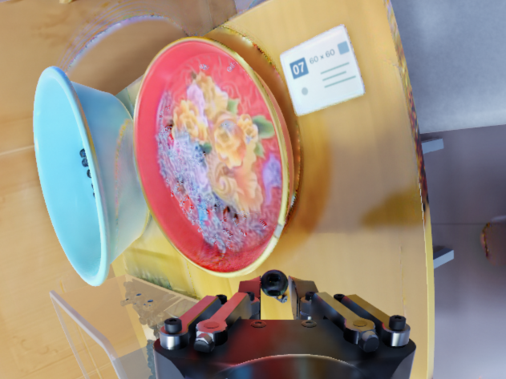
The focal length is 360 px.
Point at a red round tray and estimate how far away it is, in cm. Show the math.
Pixel: (241, 126)
Edges: (189, 37), (237, 277)
Apparent span = √((237 - 189)² + (277 - 37)²) = 245 px
Real span ≈ 21.7 cm
Distance = focal length × real span / apparent span = 360 × 21.7 / 245 = 31.9 cm
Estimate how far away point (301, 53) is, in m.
0.239
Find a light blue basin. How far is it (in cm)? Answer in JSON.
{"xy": [62, 115], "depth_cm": 50.9}
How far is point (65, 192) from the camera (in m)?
0.561
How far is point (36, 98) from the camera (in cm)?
46.0
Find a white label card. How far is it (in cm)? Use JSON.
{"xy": [325, 78], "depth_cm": 23.2}
